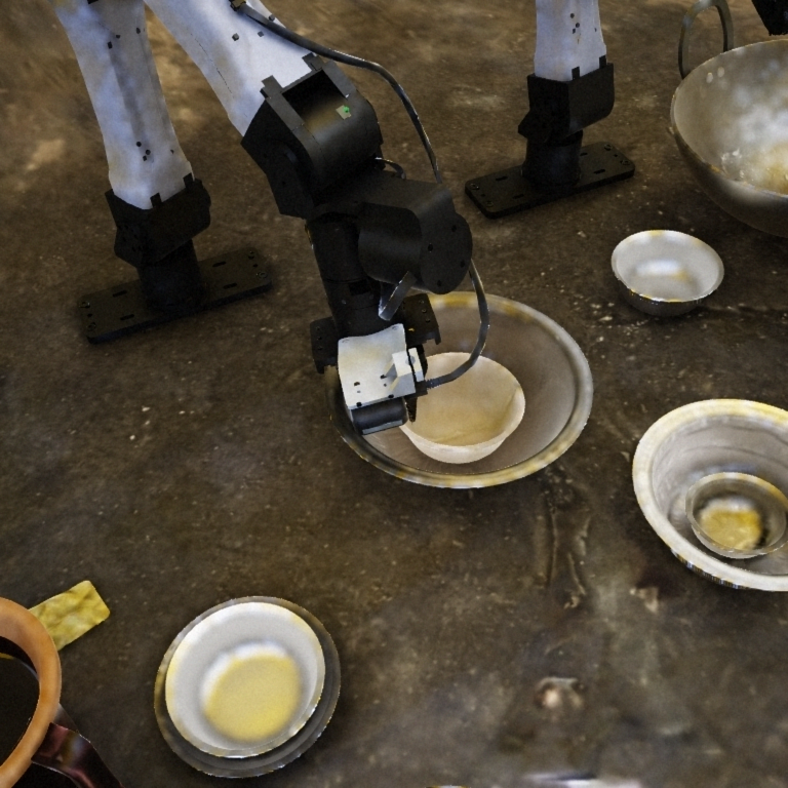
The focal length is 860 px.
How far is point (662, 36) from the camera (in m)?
1.255
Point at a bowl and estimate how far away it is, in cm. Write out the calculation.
Position in the image: (677, 273)
Opposite edges: (614, 272), (724, 272)
Size in the image = 724 − 614 = 110 px
True size ≈ 10.6 cm
Depth = focal length × true size / size in the image = 860 × 10.6 / 110 = 82.9 cm
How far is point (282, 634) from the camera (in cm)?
63.1
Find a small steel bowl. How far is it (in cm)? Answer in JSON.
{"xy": [717, 506], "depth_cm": 70.9}
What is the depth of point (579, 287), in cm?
90.1
